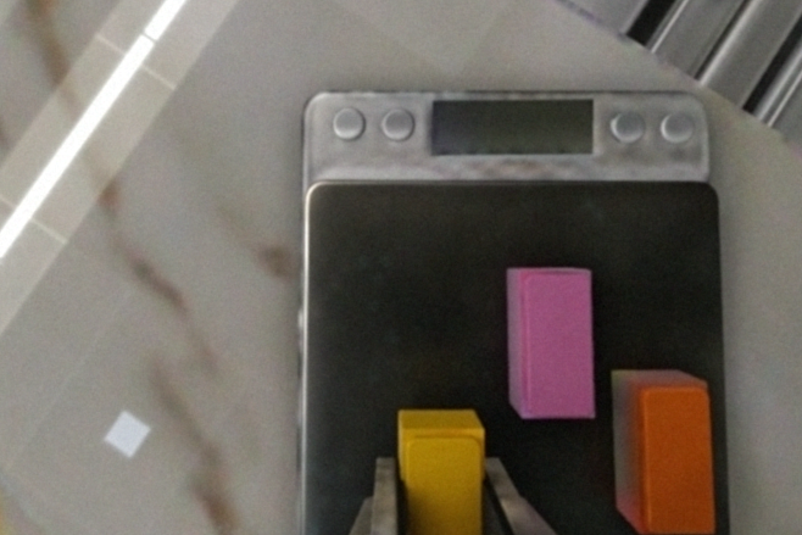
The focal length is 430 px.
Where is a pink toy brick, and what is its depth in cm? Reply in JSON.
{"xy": [546, 356], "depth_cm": 9.2}
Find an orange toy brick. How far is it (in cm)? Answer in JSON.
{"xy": [660, 472], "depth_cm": 9.0}
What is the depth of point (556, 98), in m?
0.11
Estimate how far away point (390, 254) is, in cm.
10.5
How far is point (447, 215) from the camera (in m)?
0.10
